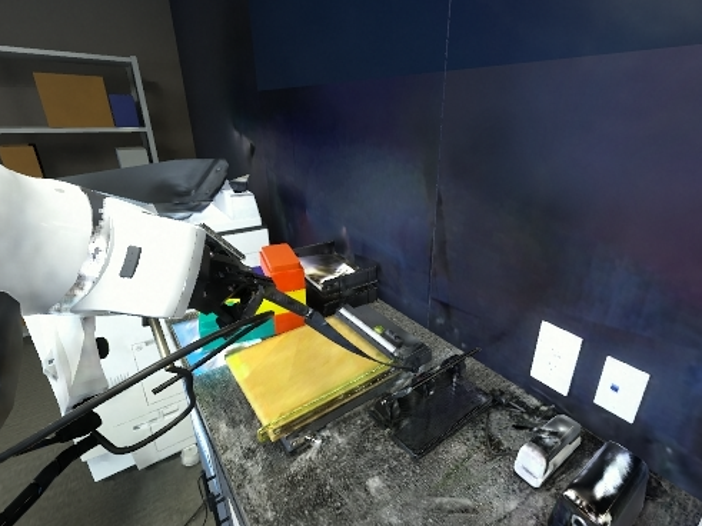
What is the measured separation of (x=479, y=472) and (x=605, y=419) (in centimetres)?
28.7

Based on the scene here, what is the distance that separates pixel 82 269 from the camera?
0.231 m

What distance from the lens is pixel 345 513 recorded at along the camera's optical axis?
23.78 inches

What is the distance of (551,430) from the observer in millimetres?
623

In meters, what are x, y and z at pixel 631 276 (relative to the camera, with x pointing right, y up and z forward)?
(0.502, -0.023, 0.569)

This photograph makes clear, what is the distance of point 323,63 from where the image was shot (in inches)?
47.65

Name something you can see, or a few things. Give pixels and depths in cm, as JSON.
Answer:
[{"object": "red giant brick", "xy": [293, 275], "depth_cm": 104.1}, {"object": "black power cable", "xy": [498, 393], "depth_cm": 79.5}, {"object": "yellow paper cutter", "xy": [302, 362], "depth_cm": 88.8}]

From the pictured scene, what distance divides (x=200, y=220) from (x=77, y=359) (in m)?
1.302

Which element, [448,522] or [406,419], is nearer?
[448,522]

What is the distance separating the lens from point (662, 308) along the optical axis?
0.540 metres

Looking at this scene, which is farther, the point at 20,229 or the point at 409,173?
the point at 409,173

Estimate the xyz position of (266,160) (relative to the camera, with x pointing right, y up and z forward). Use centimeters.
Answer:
(-40.7, 53.3, 184.7)

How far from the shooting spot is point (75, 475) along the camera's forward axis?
5.619 feet

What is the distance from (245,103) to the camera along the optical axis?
1.909 metres

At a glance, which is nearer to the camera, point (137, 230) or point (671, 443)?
point (137, 230)

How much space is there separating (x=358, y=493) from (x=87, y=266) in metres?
0.593

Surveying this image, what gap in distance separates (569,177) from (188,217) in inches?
52.68

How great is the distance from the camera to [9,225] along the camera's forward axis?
20.0cm
